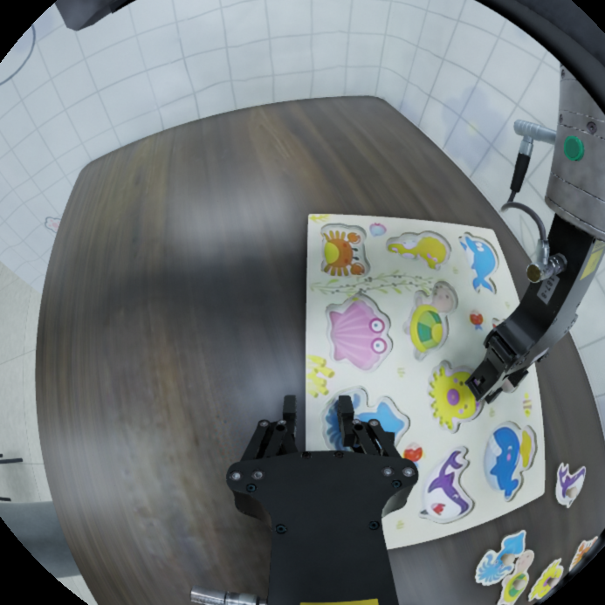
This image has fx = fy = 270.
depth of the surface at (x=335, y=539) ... 73 mm
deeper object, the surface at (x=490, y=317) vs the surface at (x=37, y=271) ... the surface at (x=37, y=271)
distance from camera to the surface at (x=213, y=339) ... 208 mm
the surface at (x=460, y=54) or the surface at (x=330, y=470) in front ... the surface at (x=330, y=470)
